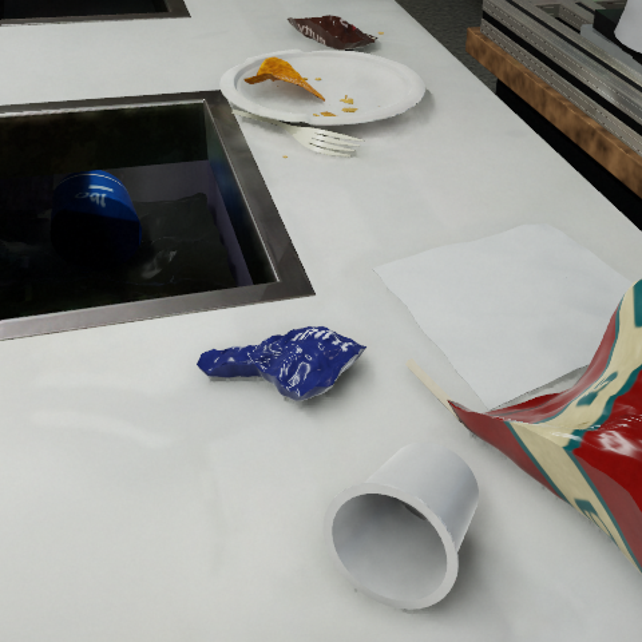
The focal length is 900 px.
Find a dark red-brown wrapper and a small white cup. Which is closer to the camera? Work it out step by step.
Dark red-brown wrapper: at (339, 30), depth ≈ 76.5 cm
Small white cup: at (377, 528), depth ≈ 32.9 cm
Compare the depths: 32.9 < 76.5
Answer: small white cup
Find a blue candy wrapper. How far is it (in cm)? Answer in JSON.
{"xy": [298, 373], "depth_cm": 39.2}
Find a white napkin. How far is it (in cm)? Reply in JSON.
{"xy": [506, 333], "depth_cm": 44.2}
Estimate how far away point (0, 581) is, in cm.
31.1
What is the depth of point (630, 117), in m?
0.74
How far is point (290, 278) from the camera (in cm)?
47.4
